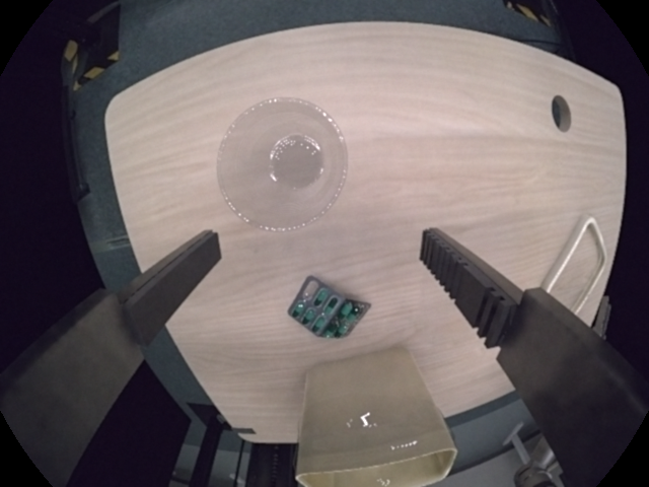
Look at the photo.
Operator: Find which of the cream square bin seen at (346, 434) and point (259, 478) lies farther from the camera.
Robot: point (259, 478)
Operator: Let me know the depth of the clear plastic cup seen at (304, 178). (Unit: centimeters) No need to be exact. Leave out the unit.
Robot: 22
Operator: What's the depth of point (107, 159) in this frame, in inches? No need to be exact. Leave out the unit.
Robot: 29
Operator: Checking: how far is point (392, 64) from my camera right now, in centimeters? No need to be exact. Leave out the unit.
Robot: 18
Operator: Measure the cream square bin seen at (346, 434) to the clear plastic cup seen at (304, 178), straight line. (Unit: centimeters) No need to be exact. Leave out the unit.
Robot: 24
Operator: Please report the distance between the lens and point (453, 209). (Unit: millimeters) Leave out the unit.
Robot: 230
